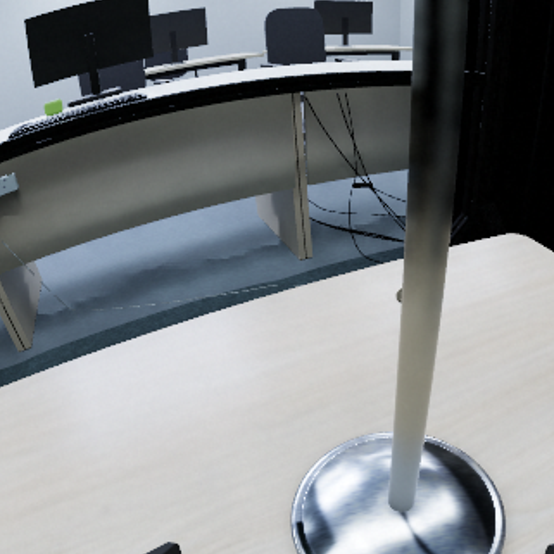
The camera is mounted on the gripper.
Query: Compute the norm of the vector from the steel utensil stand at (428, 518) to pixel (187, 421). Give it in millimetres. Reply in plain English.
Result: A straight line from the steel utensil stand at (428, 518) to pixel (187, 421) would be 215 millimeters long.
Query: Please compute the straight-line distance between pixel (119, 130) and pixel (83, 332). Give it in millimetres. Reply in plain English.
Result: The distance of pixel (119, 130) from pixel (83, 332) is about 746 millimeters.
Query: Work out how far pixel (187, 151) is from pixel (454, 456). Give it in millimetres. Reply in plain English.
Result: Pixel (187, 151) and pixel (454, 456) sit about 1439 millimeters from each other.
Query: Depth comparison between pixel (187, 151) and the steel utensil stand at (428, 518): which is farther? Reply in plain English.
Result: For pixel (187, 151) versus the steel utensil stand at (428, 518), the deeper object is pixel (187, 151).
Query: I'd like to know how much farther pixel (163, 380) is than pixel (454, 456) from where the camera is. Give it in millimetres. Reply in plain English.
Result: Relative to pixel (454, 456), pixel (163, 380) is further back by 125 millimeters.
Query: Now find how far pixel (163, 380) is from pixel (470, 157). Give it in millimetres. Reply in plain English.
Result: Pixel (470, 157) and pixel (163, 380) sit about 1265 millimeters from each other.
Query: Could you check which is nearer to the camera, pixel (187, 421) or pixel (119, 130)? Reply in plain English.
Result: From the camera's viewpoint, the closer of pixel (187, 421) and pixel (119, 130) is pixel (187, 421).
